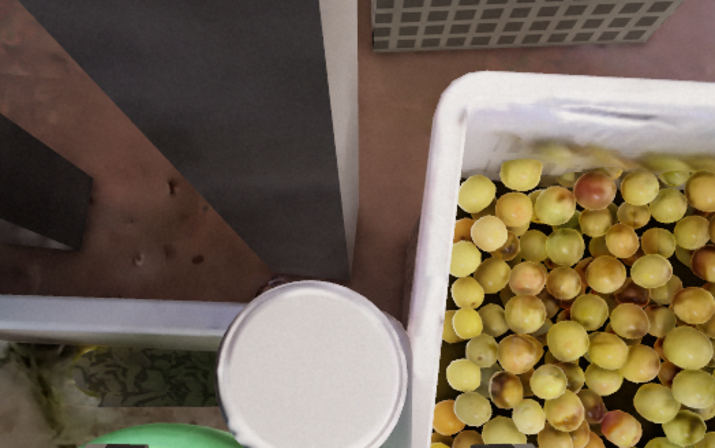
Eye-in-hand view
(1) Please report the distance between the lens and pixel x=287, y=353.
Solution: It's 20.1cm away.
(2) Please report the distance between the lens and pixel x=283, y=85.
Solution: It's 34.1cm away.
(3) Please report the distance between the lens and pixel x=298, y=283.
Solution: It's 21.2cm away.
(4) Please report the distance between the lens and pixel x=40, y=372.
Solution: It's 38.6cm away.
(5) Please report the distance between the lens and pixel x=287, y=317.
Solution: It's 20.5cm away.
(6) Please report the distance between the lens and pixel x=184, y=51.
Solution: It's 31.2cm away.
